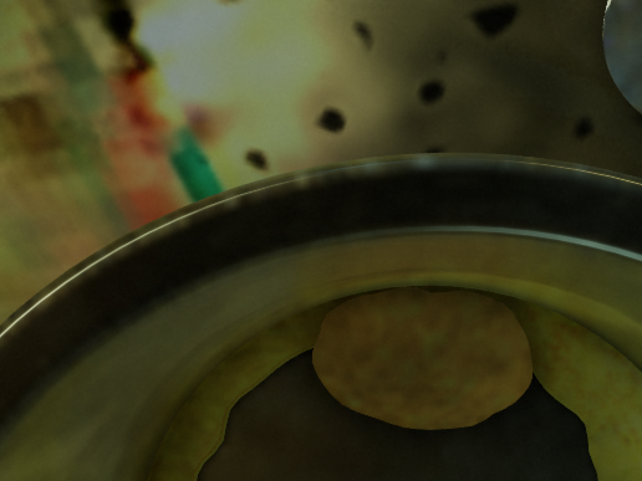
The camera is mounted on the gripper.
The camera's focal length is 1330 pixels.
### Give me the depth of the spot at (x=356, y=338).
1) 7.2 inches 2) 12.7 inches 3) 22.2 inches
1

### Give me the depth of the spot at (x=442, y=254).
1) 26.5 inches 2) 12.6 inches 3) 55.4 inches 4) 6.0 inches
4

### Give me the depth of the spot at (x=614, y=4).
1) 6.1 inches 2) 3.8 inches
1

### Give me the depth of the spot at (x=503, y=83).
1) 7.1 inches 2) 14.4 inches
1

### Give me the depth of the spot at (x=39, y=216).
1) 7.4 inches 2) 15.3 inches
1

### Give me the depth of the spot at (x=348, y=271).
1) 6.4 inches 2) 3.5 inches
1

### At what distance from the camera does the spot at (x=554, y=412) appear?
1) 3.8 inches 2) 7.5 inches
2

